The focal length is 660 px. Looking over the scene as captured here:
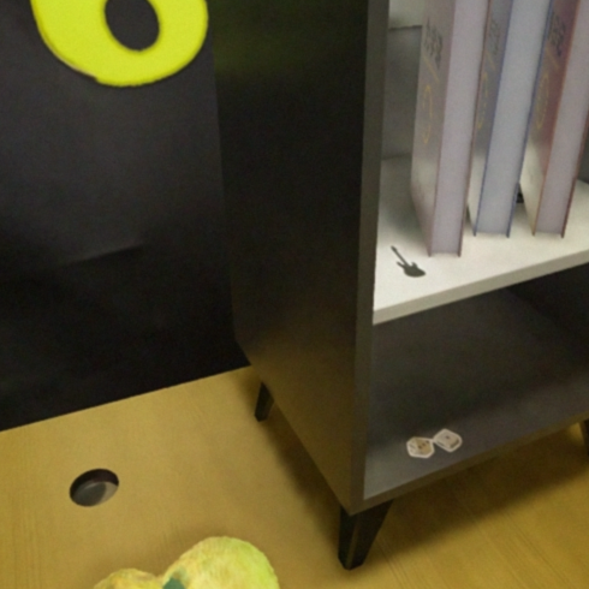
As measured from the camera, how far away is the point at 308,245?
56.9 centimetres

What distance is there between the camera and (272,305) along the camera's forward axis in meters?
0.70

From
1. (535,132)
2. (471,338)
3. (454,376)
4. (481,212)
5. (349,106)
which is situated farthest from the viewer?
(471,338)

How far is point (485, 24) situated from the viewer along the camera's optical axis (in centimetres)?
50.9

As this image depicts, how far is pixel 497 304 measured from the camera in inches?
35.80

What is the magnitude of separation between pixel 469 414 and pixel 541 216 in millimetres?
230

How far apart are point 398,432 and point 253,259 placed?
24.2cm

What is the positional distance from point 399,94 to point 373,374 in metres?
0.34

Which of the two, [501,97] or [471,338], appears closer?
[501,97]

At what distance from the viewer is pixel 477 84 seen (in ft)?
1.75

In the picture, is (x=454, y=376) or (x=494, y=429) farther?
(x=454, y=376)

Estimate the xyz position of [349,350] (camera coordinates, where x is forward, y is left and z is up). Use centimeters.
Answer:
(54.3, -4.5, -4.5)

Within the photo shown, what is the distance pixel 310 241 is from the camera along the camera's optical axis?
561 millimetres

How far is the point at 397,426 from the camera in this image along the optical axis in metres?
0.72

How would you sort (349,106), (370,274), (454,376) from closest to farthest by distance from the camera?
(349,106) → (370,274) → (454,376)

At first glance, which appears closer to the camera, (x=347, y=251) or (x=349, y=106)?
(x=349, y=106)

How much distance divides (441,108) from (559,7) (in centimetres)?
18.2

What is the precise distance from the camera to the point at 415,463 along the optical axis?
0.67 m

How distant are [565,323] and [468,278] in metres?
0.33

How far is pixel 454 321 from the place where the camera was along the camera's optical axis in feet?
2.88

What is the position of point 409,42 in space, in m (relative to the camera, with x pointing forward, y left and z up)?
(0.765, -0.136, 0.297)

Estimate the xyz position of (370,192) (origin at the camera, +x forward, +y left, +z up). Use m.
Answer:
(0.461, -0.054, 0.071)

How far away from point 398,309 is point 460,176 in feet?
0.44
